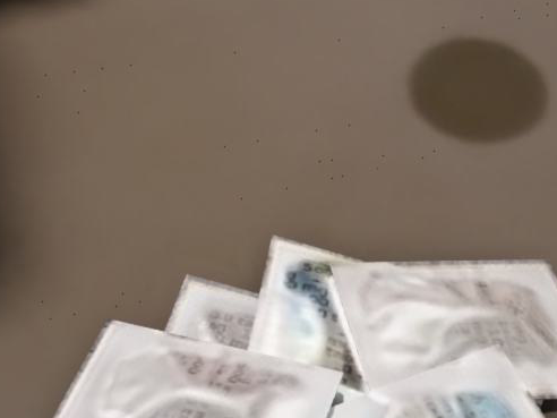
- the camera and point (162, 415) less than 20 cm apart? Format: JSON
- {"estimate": false}
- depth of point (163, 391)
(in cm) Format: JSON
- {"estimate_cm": 37.7}
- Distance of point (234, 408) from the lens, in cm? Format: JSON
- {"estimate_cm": 37.1}
